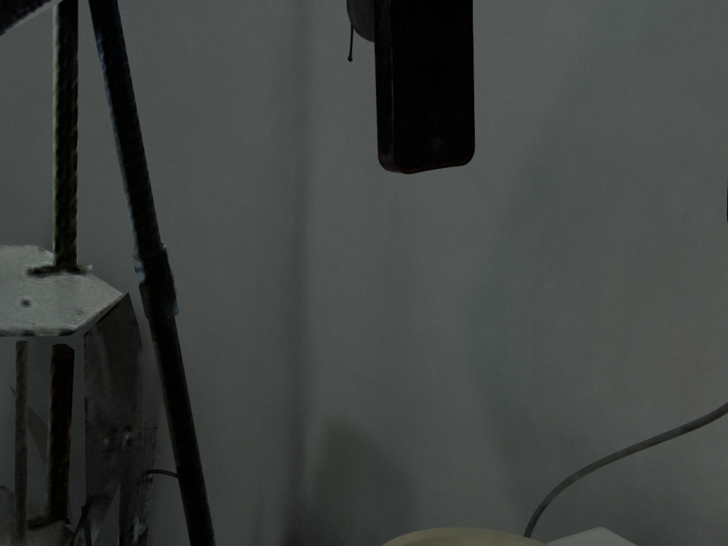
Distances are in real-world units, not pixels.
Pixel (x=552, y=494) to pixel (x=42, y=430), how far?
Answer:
Estimated: 0.97 m.
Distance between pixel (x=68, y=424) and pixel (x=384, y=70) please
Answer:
They're about 1.66 m apart.
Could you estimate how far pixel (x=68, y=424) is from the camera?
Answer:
1.93 m or so.
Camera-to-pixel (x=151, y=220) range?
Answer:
About 1.43 m from the camera.
